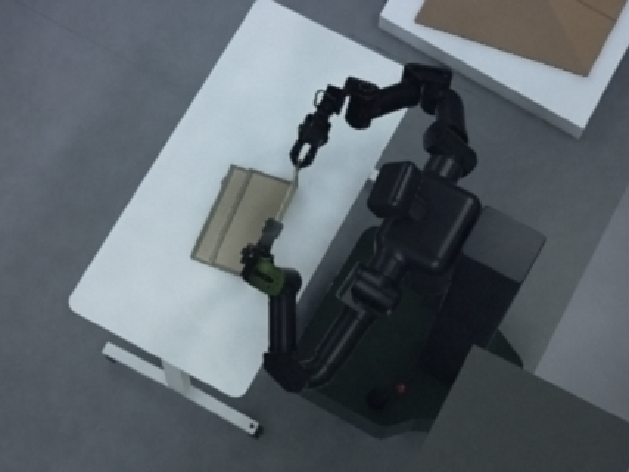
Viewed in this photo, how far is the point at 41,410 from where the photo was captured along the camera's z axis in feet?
16.439

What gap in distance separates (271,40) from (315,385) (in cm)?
131.9

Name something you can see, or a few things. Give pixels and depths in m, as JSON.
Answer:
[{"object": "white box", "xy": [495, 68], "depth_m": 5.385}]

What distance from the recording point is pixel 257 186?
445.5cm

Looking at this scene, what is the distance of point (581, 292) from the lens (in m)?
5.193

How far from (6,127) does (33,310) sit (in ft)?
2.356

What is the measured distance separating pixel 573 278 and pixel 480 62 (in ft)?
2.853

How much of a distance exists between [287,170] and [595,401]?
143.4 centimetres

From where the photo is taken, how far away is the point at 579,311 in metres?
5.169

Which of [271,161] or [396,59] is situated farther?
[396,59]

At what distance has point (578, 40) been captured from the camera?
5.421 meters

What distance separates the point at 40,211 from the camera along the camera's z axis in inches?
207.11

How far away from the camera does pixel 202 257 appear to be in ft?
14.348

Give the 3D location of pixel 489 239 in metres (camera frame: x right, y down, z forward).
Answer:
(0.447, 0.009, 3.708)

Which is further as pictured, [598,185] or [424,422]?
[598,185]

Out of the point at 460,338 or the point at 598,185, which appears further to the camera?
the point at 598,185

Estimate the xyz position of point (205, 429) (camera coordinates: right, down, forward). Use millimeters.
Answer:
(-374, 665, 4998)

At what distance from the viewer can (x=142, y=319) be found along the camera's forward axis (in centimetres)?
430.4
